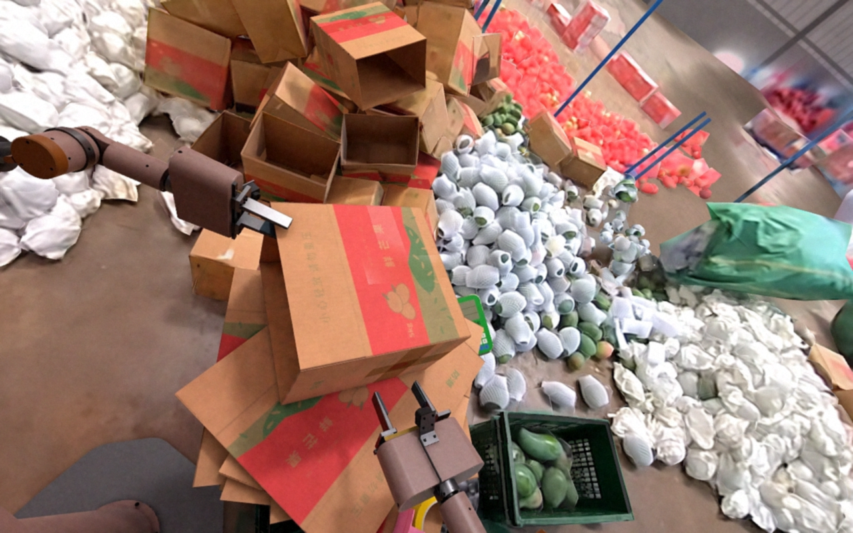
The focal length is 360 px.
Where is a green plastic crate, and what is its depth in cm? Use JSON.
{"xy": [612, 508], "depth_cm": 141.9}
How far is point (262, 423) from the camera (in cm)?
61.8
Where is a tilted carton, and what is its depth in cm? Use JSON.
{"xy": [385, 50], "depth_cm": 122.6}
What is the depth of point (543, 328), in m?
1.993
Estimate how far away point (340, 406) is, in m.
0.687
